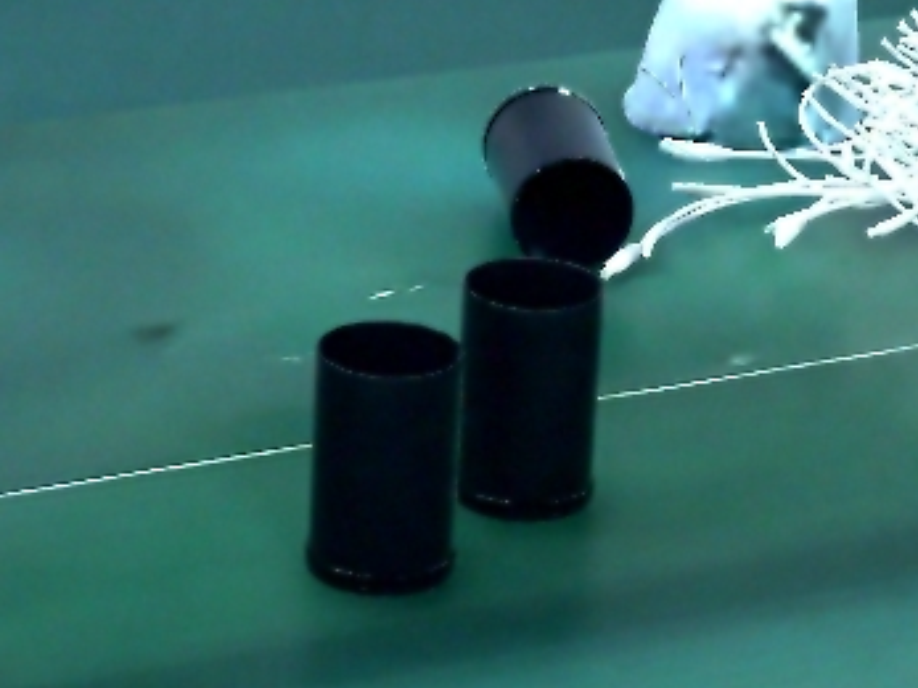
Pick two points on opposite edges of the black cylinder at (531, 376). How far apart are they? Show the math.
True span ≈ 11.6 cm
Opposite edges: (529, 523), (533, 256)
Span in pixels = √((533 − 529)² + (523 − 256)²) = 267 px
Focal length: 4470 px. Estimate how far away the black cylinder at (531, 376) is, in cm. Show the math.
Depth = focal length × true span ÷ span in pixels = 4470 × 11.6 ÷ 267 = 194.2 cm
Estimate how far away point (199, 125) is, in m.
2.334
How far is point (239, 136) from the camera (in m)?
2.324
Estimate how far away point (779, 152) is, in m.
2.347
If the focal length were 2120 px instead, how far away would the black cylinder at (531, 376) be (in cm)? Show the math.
Depth = focal length × true span ÷ span in pixels = 2120 × 11.6 ÷ 267 = 92.1 cm
